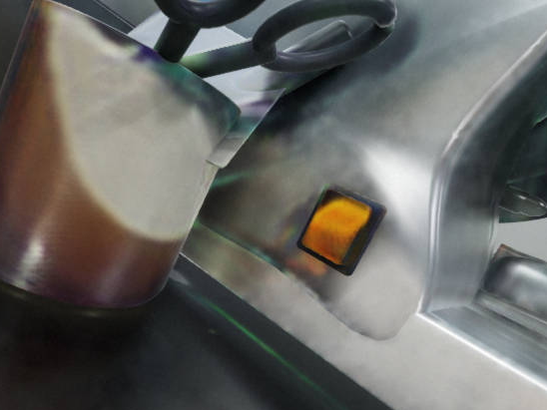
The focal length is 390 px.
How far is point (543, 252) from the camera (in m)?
0.973
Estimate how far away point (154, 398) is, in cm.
10.7
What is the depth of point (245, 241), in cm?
16.6
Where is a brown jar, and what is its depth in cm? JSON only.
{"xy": [52, 210], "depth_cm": 11.6}
